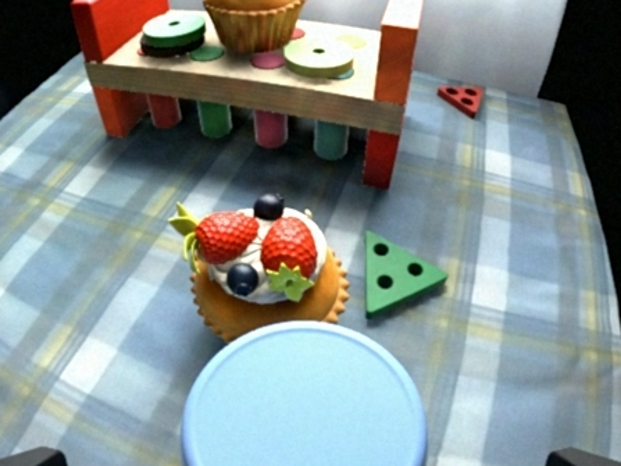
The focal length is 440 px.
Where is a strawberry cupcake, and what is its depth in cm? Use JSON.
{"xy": [249, 290], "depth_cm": 16.0}
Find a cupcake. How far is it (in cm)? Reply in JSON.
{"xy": [263, 21], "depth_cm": 24.5}
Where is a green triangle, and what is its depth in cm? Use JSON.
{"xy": [378, 269], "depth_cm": 22.8}
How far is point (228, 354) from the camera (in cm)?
9.2
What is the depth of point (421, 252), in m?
0.24
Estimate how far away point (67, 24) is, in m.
0.60
